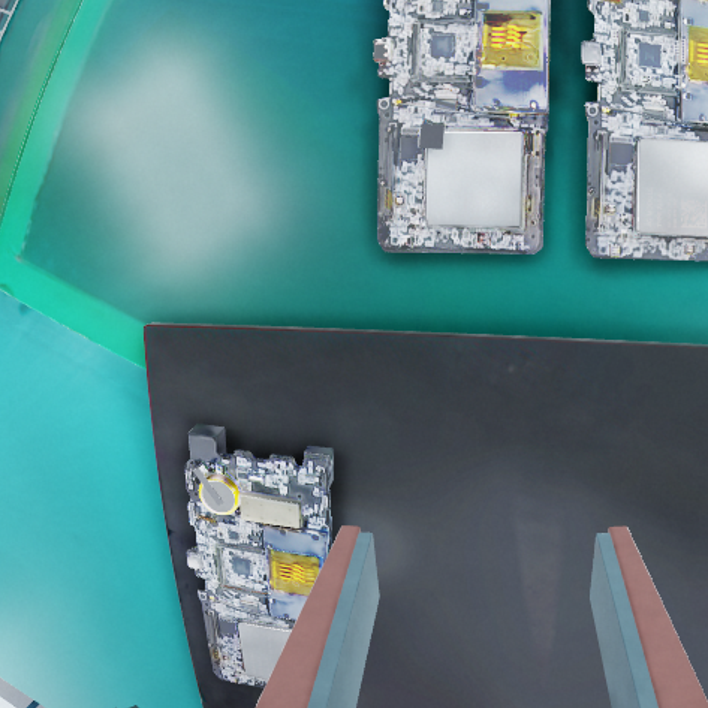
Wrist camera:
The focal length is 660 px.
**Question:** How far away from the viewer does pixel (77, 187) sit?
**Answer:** 32.1 cm.

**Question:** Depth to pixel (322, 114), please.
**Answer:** 28.5 cm.

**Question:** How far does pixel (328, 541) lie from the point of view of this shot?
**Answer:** 30.3 cm.

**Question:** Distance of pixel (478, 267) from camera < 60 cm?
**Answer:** Yes.

